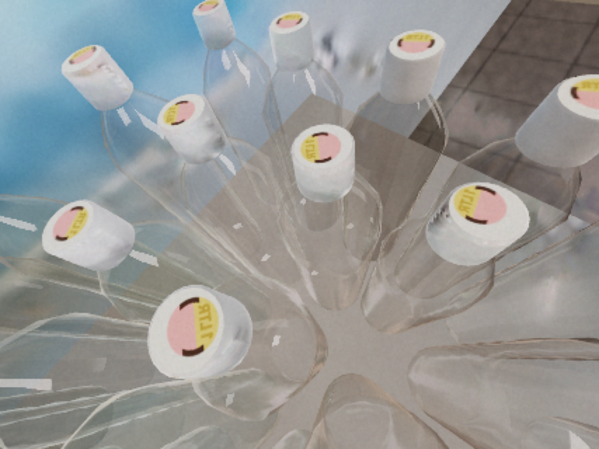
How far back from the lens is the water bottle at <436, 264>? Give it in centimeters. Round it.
13 cm
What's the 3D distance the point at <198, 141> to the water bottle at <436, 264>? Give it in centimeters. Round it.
13 cm
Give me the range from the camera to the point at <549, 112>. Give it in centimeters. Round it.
11 cm
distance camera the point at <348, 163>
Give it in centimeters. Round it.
11 cm
